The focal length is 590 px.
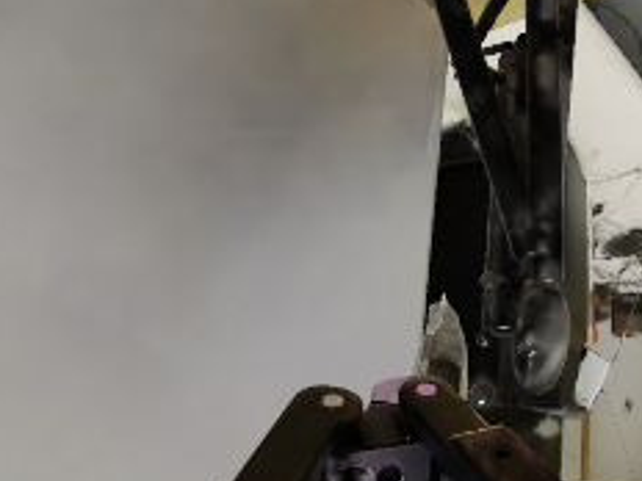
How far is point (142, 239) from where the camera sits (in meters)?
0.173

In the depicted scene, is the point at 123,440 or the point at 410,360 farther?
the point at 410,360

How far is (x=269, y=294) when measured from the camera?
0.199 m

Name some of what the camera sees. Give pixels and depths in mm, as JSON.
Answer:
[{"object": "black tripod", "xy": [521, 147], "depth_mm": 175}]

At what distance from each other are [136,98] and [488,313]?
0.126m

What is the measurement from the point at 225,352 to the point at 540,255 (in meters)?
0.101

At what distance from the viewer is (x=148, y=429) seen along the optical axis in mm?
163

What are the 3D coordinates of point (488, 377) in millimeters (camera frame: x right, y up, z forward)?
(201, -169, 690)

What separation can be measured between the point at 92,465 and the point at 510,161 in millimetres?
145

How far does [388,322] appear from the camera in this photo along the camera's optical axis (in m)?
0.233

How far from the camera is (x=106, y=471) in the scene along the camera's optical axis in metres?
0.152

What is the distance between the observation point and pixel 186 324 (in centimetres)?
17.8

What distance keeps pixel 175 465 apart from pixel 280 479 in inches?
3.51

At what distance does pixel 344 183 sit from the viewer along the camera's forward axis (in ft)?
0.755

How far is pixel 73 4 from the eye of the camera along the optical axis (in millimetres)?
167

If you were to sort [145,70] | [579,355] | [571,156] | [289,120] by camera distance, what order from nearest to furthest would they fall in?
[145,70] → [289,120] → [579,355] → [571,156]

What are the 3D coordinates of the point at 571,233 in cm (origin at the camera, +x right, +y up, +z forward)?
(33.9, 1.0, 75.3)

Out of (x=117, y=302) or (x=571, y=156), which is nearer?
(x=117, y=302)
